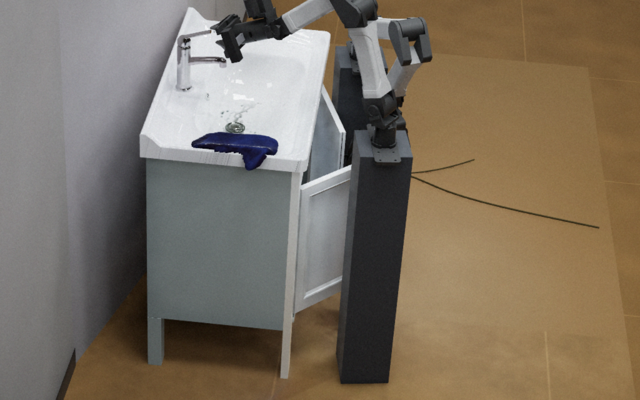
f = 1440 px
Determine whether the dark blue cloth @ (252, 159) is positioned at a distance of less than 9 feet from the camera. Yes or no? No
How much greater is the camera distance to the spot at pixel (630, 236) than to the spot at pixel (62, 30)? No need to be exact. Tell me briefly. By about 4 feet.
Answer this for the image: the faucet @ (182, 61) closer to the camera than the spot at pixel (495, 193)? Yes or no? Yes
